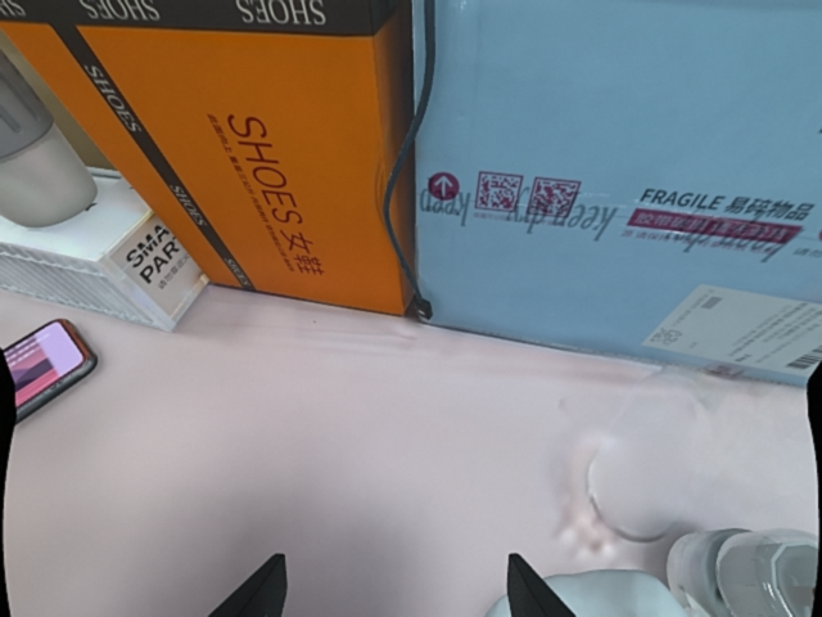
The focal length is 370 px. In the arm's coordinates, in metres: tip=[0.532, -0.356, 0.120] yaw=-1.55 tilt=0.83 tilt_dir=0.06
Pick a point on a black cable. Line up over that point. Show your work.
Black cable: at (428, 13)
Where the gripper would land: (413, 571)
Error right in the image ≈ 0.015 m
Error up in the image ≈ 0.161 m
Image right, in the arm's axes = (cos(yaw), sin(yaw)) = (cos(-1.55), sin(-1.55)) = (0.021, -1.000)
Image up, in the arm's axes = (-sin(yaw), cos(yaw)) = (1.000, 0.021)
Move = error right × image right + error up × image up = 0.015 × (0.021, -1.000) + 0.161 × (1.000, 0.021) = (0.161, -0.012) m
New position = tip + move = (0.532, -0.356) + (0.161, -0.012) = (0.693, -0.368) m
Length of the move = √(0.161² + (-0.012)²) = 0.161 m
Lined up to begin with (within 0.02 m)? 0.161 ≥ 0.02, so no
